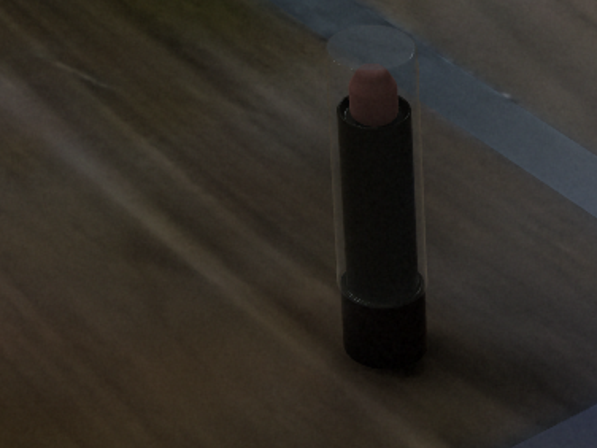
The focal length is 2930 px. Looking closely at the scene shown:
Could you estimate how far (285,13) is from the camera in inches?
30.31

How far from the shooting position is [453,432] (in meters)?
0.622

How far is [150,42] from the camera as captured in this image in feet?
2.496

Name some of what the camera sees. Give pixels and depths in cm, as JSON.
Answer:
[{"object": "black cylinder", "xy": [375, 345], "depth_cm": 63.7}]

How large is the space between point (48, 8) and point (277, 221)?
12.1 centimetres

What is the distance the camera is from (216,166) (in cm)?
71.1

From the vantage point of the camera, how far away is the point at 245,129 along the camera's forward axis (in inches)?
28.51

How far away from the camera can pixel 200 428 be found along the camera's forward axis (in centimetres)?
62.7

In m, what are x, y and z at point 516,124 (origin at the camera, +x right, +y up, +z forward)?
(0.054, 0.024, 0.720)

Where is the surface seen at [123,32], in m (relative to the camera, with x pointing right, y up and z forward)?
(-0.046, 0.050, 0.765)

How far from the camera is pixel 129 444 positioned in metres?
0.624

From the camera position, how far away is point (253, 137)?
28.38 inches
